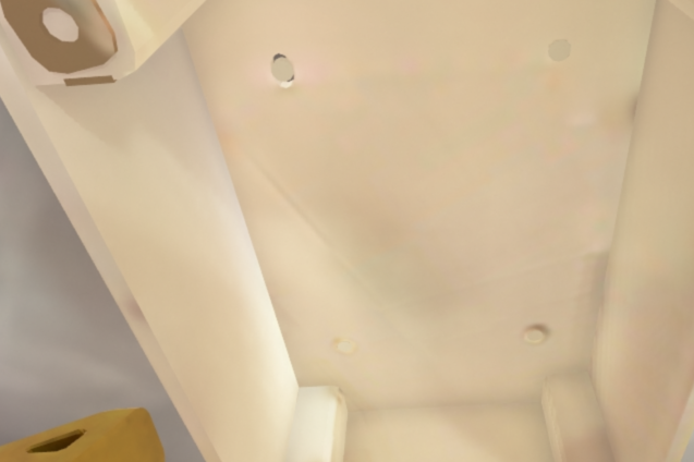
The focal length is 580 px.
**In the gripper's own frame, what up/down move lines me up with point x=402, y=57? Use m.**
0.053 meters up.

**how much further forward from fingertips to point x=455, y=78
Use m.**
0.015 meters.

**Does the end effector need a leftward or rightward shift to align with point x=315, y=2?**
Left.

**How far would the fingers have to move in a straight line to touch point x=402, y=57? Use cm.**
5.6 centimeters.

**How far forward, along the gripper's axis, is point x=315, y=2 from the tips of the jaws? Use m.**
0.013 meters.

